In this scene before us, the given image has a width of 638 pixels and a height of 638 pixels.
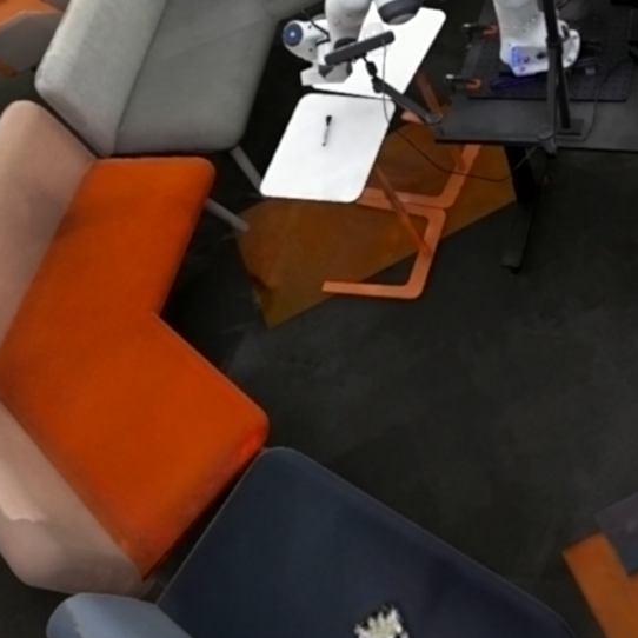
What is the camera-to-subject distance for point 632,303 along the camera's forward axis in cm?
253.6

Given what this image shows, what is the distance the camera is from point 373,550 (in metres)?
2.049

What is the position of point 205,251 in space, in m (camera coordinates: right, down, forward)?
(-0.475, -0.289, 3.358)

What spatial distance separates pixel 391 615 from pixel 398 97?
4.157ft

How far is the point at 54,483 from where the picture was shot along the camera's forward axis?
7.894ft

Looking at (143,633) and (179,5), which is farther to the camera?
(179,5)

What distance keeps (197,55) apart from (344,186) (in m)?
1.221

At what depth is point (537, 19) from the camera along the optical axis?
2.030 meters

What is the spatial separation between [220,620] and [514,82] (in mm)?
1684

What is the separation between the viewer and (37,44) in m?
3.773

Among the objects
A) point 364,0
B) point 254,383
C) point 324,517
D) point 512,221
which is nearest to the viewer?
point 364,0

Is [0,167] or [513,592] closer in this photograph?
[513,592]

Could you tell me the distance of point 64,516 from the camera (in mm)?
2232

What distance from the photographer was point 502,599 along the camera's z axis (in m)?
1.880

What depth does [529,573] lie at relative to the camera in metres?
2.291

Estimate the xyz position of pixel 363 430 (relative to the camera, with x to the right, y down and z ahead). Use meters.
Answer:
(0.155, 0.384, 2.708)

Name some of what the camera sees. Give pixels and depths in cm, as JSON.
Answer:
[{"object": "table", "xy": [334, 179], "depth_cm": 242.9}]

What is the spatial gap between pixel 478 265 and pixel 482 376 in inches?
17.43
